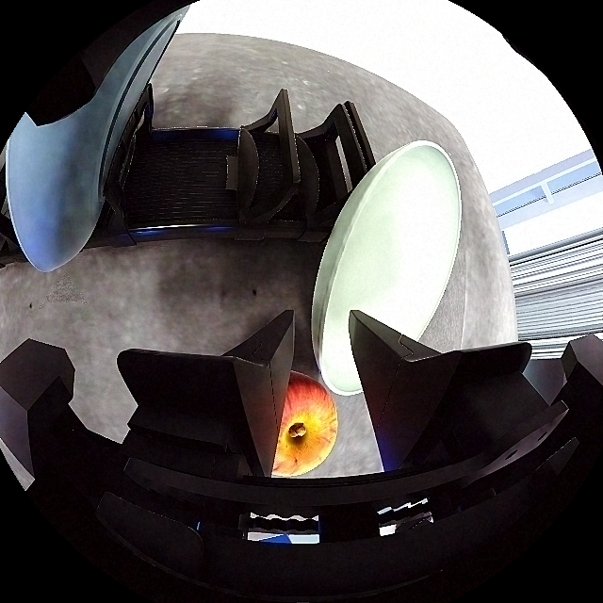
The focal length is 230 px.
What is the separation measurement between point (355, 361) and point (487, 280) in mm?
410

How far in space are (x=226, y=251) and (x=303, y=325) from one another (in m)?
0.087

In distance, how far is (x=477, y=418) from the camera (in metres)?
0.031

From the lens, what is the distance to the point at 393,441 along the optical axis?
60mm

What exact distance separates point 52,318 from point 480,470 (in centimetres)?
25.2

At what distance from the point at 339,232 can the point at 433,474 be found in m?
0.085

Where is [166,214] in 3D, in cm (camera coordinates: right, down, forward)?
(-10.5, -6.8, 15.0)

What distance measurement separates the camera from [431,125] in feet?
1.208

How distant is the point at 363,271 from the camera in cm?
14.4

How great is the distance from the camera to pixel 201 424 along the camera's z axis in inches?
1.52

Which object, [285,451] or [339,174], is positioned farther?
[339,174]

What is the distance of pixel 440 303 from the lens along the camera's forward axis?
263 millimetres

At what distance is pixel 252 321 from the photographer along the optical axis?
0.176 metres

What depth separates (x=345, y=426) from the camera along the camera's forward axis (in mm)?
193

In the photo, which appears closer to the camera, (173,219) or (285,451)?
(285,451)

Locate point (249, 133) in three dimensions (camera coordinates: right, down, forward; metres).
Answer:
(-0.046, -0.149, 0.164)

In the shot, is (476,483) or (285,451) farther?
(285,451)
